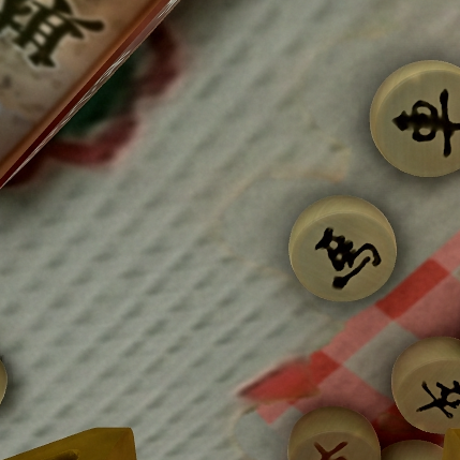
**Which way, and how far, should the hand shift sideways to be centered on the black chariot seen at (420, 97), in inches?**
Right 1.2 inches.

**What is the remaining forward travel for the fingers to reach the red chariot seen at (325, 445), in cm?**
Around 6.7 centimeters.

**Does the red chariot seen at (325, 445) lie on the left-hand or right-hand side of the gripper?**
Right.

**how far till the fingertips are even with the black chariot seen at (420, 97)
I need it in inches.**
Around 2.6 inches.

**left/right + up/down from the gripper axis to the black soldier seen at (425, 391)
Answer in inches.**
Right 1.5 inches; down 1.9 inches.

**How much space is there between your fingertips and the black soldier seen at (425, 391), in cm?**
Around 9.0 centimeters.

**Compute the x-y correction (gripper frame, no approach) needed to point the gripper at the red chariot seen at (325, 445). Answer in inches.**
Right 0.5 inches; down 2.6 inches.

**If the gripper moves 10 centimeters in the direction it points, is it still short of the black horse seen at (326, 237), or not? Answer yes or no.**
No.

